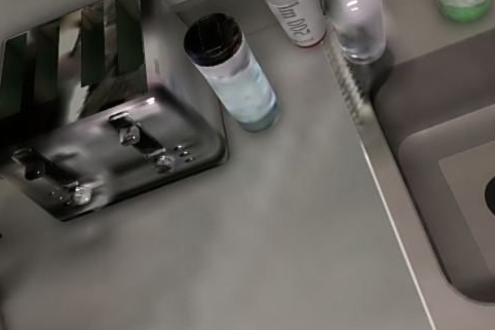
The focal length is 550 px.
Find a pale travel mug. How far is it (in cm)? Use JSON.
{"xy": [241, 69], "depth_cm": 67.0}
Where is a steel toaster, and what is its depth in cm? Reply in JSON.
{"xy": [76, 129], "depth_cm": 63.9}
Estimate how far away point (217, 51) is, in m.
0.638
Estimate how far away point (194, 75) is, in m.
0.765
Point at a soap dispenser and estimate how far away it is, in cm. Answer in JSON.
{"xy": [367, 44], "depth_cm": 75.0}
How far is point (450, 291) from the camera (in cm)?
59.3
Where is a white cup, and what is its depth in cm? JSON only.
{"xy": [288, 3], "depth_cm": 83.2}
